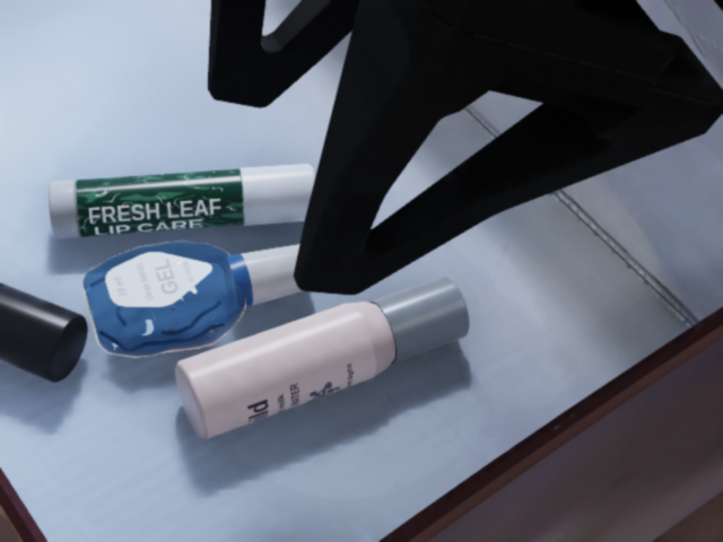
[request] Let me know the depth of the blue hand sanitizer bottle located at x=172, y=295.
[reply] Approximately 0.322 m.
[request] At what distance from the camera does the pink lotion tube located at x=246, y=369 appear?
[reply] Approximately 0.307 m.
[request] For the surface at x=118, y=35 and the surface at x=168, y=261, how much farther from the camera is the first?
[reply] Approximately 0.074 m.
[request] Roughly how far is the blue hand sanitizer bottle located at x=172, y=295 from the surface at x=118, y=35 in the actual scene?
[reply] Approximately 0.115 m.
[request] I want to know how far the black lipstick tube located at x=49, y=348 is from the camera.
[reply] Approximately 0.310 m.
